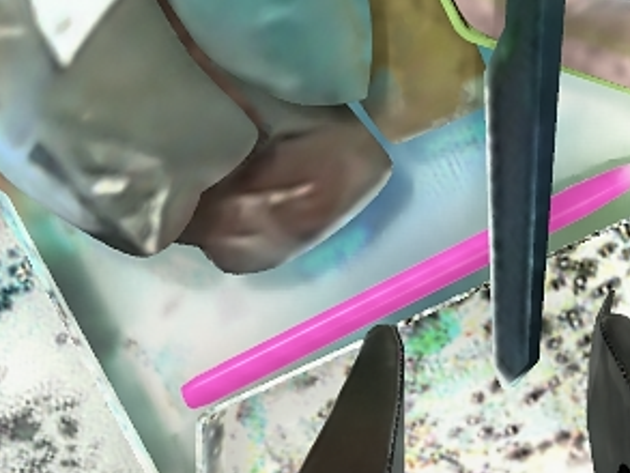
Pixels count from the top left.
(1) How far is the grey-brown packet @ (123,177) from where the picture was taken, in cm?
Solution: around 17.2 centimetres
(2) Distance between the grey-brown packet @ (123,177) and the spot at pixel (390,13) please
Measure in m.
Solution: around 0.067 metres
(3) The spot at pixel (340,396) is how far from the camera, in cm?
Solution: around 8.3 centimetres
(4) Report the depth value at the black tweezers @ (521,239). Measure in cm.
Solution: around 14.9 centimetres
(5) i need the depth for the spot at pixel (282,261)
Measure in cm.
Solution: around 17.4 centimetres
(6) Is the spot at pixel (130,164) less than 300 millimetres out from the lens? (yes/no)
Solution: yes
